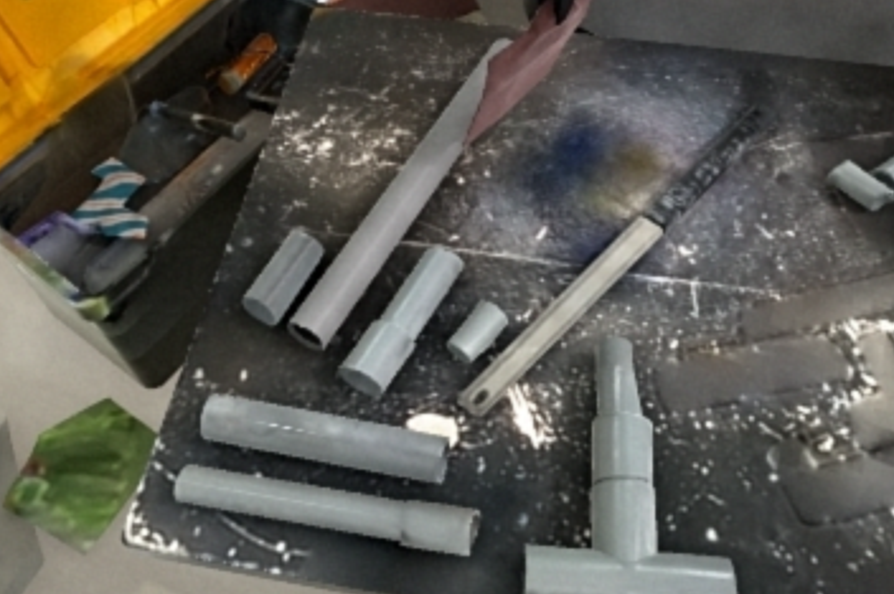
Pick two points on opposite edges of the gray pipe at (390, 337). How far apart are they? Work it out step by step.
Real span ~ 10.6 cm
Edge pixels: (355, 388), (451, 251)
Span in pixels = sqrt((451 - 355)**2 + (388 - 251)**2) = 167 px
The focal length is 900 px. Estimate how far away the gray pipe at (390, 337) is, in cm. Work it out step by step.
Depth = focal length * real span / span in pixels = 900 * 10.6 / 167 = 57.1 cm
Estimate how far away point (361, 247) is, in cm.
57.3
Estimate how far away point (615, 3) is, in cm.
87.1
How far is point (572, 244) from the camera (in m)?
0.60
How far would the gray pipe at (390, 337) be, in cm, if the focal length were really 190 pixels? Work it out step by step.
Depth = focal length * real span / span in pixels = 190 * 10.6 / 167 = 12.1 cm
